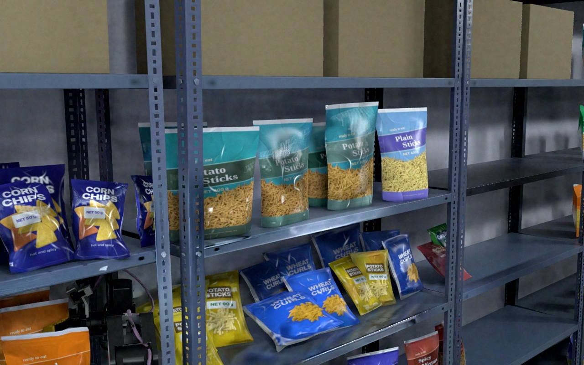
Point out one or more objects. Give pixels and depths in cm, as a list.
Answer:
- blue purple snack bag (404, 156): 215.5 cm
- yellow crisp packet (370, 267): 235.8 cm
- blue crisp packet (105, 226): 144.3 cm
- teal snack bag (351, 169): 200.5 cm

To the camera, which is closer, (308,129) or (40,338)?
(40,338)

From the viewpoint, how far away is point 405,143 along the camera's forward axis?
2.17 m

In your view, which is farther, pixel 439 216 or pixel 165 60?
pixel 439 216

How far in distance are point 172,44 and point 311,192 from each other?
0.63 meters

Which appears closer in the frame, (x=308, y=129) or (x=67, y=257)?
(x=67, y=257)

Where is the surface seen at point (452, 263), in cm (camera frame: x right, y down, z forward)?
(56.2, 28.1, 240.2)

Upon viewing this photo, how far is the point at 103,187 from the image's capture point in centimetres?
149.8

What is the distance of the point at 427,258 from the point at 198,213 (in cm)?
132.8

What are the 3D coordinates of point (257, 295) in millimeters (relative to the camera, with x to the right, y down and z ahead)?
(-108, 356, 2159)

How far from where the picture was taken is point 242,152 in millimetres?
1678

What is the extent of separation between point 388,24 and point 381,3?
72 mm

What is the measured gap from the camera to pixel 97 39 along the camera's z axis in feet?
4.76

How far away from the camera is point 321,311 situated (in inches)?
81.15

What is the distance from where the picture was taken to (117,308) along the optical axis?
1.60 meters

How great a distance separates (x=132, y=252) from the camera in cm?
149.1

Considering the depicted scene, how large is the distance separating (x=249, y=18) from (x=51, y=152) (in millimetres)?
610

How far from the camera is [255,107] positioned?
223.8 centimetres
